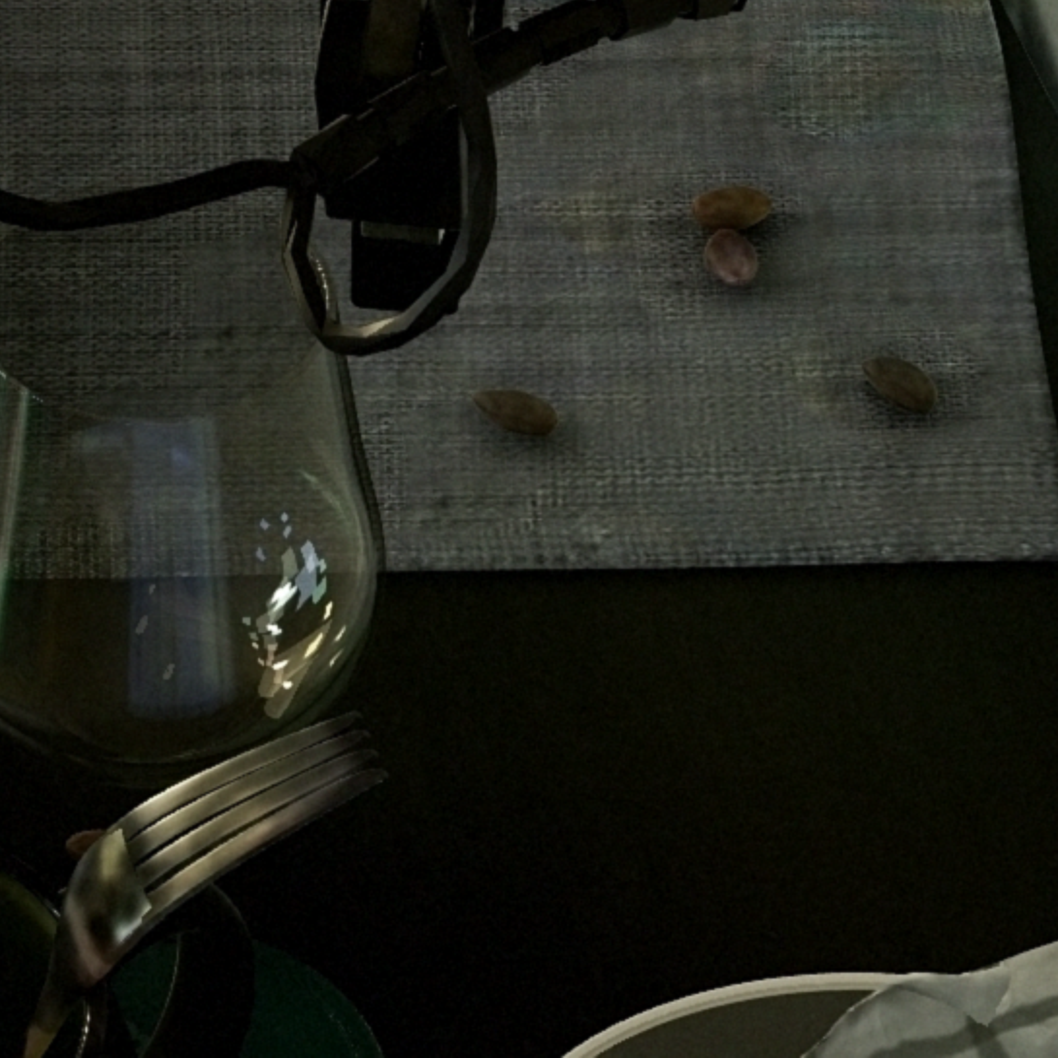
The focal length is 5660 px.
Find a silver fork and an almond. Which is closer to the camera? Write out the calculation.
Silver fork: pixel (169, 826), depth ≈ 91.6 cm
Almond: pixel (499, 406), depth ≈ 117.8 cm
Depths: 91.6 < 117.8
Answer: silver fork
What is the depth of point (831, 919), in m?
1.093
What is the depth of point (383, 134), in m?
1.008
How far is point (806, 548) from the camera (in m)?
1.164
